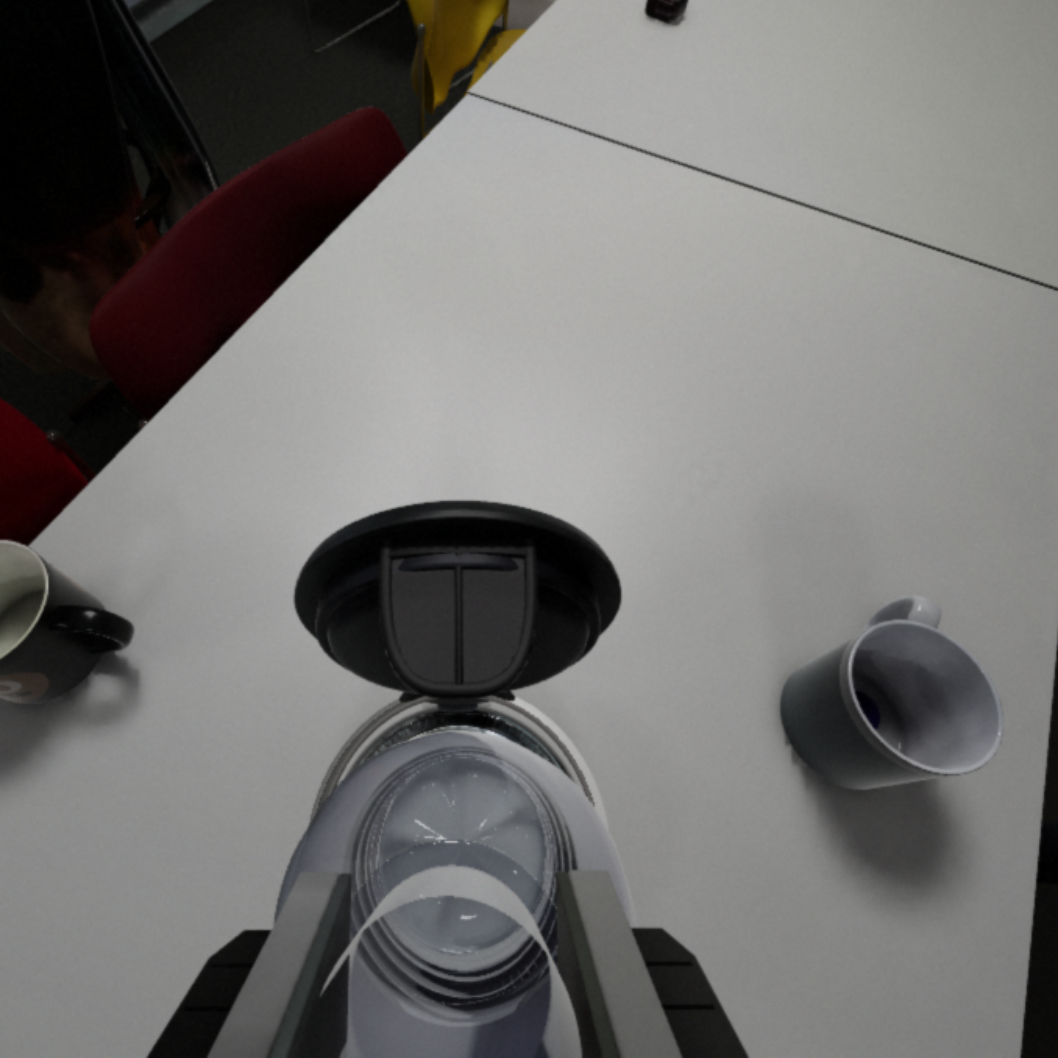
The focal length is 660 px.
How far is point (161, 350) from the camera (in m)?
0.677
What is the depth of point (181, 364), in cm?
70.0
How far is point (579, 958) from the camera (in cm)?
6.2
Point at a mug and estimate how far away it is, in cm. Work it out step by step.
Position in the image: (916, 709)
Edges: (814, 771), (973, 657)
Size in the image = sqrt((973 - 814)**2 + (771 - 657)**2) = 196 px
True size ~ 12.5 cm
Distance = focal length * true size / size in the image = 660 * 12.5 / 196 = 42.1 cm
